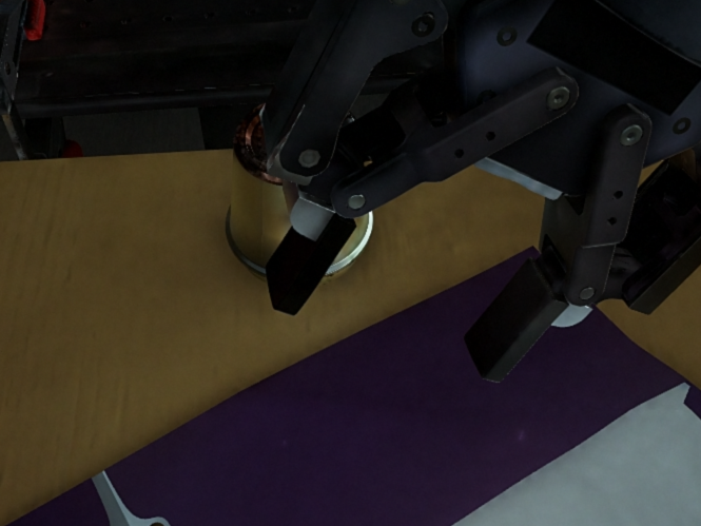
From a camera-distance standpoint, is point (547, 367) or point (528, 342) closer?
point (528, 342)

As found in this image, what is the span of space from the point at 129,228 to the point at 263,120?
0.25 meters

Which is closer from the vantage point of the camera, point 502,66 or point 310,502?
point 502,66

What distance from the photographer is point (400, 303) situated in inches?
17.58

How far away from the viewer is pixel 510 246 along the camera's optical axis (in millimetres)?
468

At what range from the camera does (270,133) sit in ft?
0.79

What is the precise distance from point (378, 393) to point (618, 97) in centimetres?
19.7

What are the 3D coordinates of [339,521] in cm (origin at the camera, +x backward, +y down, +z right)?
(-37.0, 10.4, -0.4)

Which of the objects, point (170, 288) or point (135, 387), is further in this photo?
point (170, 288)

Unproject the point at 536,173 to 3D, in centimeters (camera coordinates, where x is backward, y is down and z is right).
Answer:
(-25.6, -2.4, 5.0)

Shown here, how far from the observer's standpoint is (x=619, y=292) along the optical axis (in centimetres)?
29.4

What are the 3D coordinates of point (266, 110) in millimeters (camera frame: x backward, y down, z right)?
(-249, -41, -23)

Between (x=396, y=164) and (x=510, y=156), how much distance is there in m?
0.03

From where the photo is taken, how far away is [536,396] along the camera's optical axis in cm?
40.7

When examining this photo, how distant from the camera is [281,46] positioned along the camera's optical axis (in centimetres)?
56.0

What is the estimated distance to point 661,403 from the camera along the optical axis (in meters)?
0.40

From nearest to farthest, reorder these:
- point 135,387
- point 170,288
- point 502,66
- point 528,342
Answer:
point 502,66
point 528,342
point 135,387
point 170,288

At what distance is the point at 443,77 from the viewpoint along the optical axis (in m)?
0.26

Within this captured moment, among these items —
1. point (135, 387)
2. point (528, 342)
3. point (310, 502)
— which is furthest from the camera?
point (135, 387)

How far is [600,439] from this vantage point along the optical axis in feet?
1.28

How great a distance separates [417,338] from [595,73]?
0.21 m

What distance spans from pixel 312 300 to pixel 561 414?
127mm

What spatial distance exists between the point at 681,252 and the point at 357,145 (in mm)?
102
